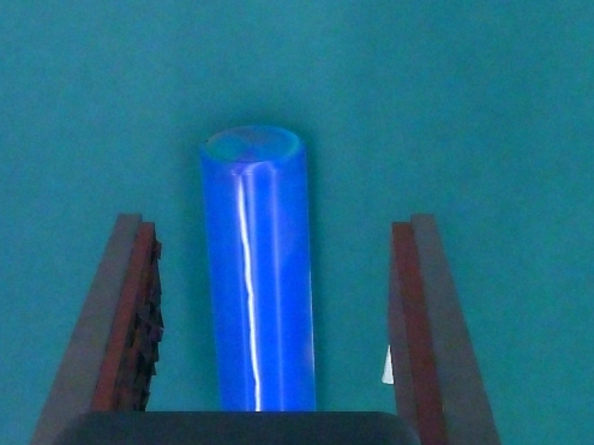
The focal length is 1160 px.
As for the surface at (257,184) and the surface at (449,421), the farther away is the surface at (257,184).
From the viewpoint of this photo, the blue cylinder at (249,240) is 19.5 cm away.
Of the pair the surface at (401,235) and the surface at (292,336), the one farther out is the surface at (292,336).
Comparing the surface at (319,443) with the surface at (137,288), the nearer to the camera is the surface at (319,443).
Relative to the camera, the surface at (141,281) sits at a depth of 16.0 cm.
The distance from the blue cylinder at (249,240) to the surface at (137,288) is 4.1 cm.
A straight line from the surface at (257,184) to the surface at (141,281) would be 3.7 cm long.
